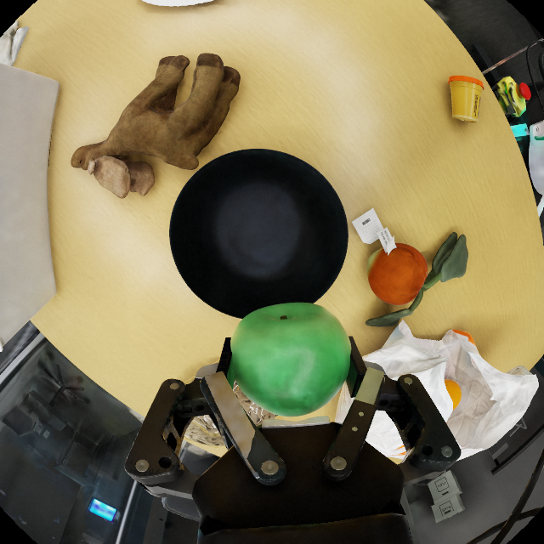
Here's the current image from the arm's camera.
Question: Work out how far the green toy apple at (304, 354) is from the black bowl at (273, 213). Round it. Tell me briefly.
Answer: Just about 19 centimetres.

Question: Looking at this photo, what's the depth of the yellow container at (462, 92)? Round it. Tell me briefly.
Answer: Approximately 18 centimetres.

Question: For this image, determine the depth of the brown toy moose at (209, 88). Round it. Tell me briefly.
Answer: 18 centimetres from the camera.

Question: the depth at the black bowl at (273, 213)? Round it. Tell me briefly.
Answer: Maybe 28 centimetres.

Question: Please tell me the depth of point (257, 334) as seen from the camera. Round it. Answer in a sentence.
Answer: It's about 13 centimetres away.

Question: Checking: how far is the green toy apple at (304, 354) from my camera right now? Round it. Tell me briefly.
Answer: About 12 centimetres.

